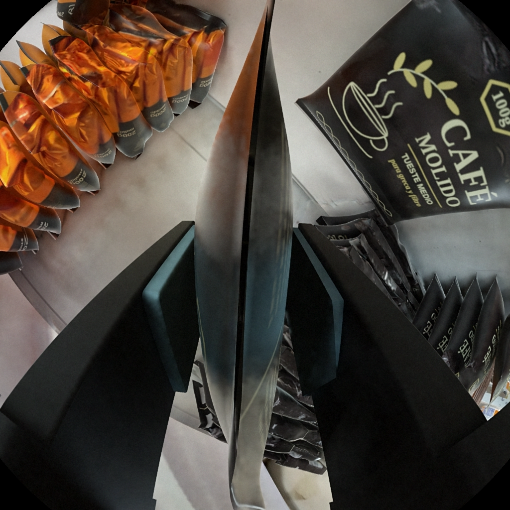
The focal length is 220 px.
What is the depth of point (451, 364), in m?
0.150
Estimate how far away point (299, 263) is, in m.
0.056
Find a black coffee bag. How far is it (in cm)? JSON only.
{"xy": [232, 281], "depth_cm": 2.1}
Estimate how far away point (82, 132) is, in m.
0.130
